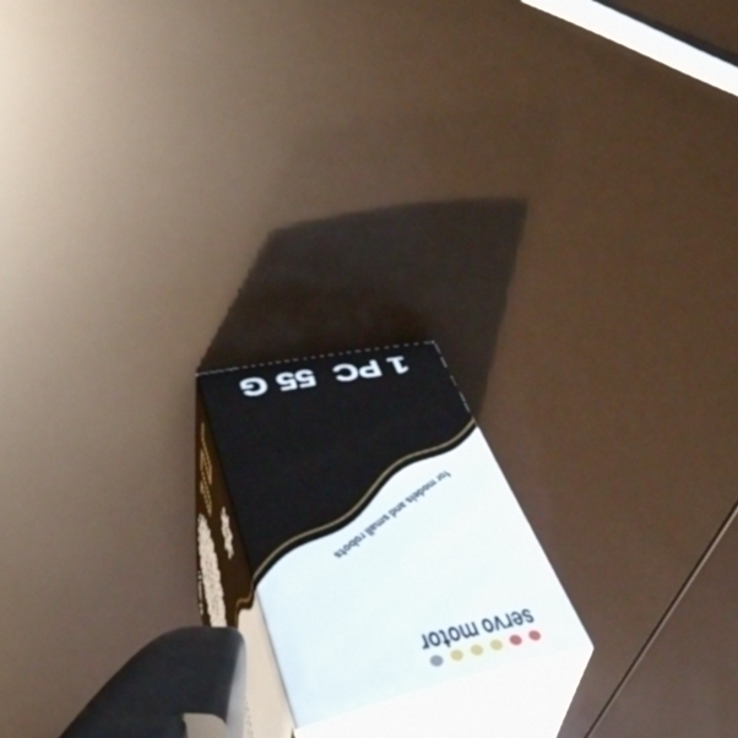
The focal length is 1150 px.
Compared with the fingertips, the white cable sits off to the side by 3.6 centimeters to the right.
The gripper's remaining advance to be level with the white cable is 9.9 centimeters.
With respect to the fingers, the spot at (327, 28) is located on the left.
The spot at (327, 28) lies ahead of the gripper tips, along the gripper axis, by 8.6 centimeters.
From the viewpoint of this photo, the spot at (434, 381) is 16.8 centimeters away.
